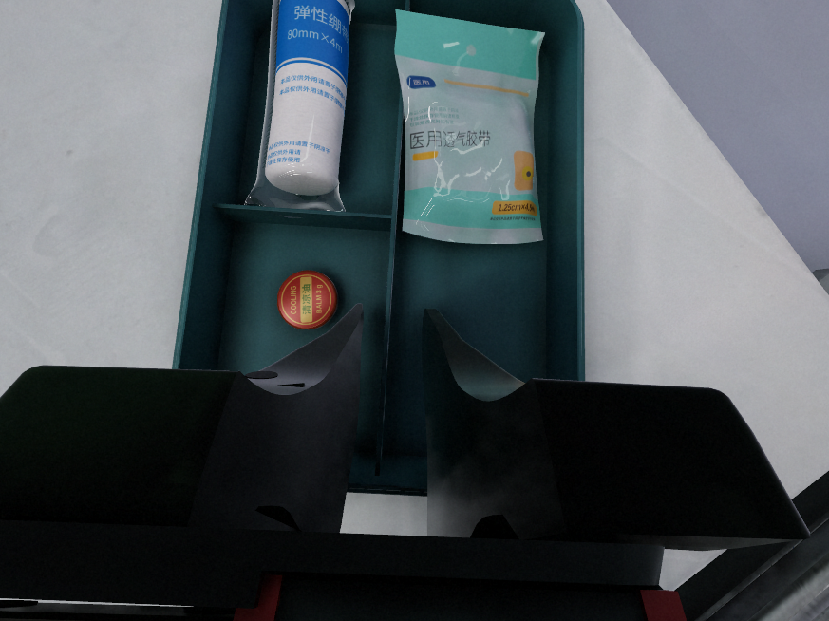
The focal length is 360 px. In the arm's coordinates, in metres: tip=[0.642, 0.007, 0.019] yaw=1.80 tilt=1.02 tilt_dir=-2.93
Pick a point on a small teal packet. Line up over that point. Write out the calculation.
Small teal packet: pixel (476, 92)
Going straight down, the gripper lands at: (399, 302)
Gap right in the picture ≈ 0.032 m
Gap up in the picture ≈ 0.096 m
Picture right, in the arm's axes = (cos(yaw), sin(yaw)) = (cos(1.80), sin(1.80)) = (-0.227, 0.974)
Picture up, in the arm's axes = (-sin(yaw), cos(yaw)) = (-0.974, -0.227)
Move = gap right * picture right + gap up * picture up = 0.032 * (-0.227, 0.974) + 0.096 * (-0.974, -0.227) = (-0.101, 0.009) m
Goal = tip + move = (0.642, 0.007) + (-0.101, 0.009) = (0.541, 0.016) m
Distance to move = sqrt((-0.101)^2 + 0.009^2) = 0.101 m
Lined up before the move (within 0.02 m)? 0.101 >= 0.02, so no
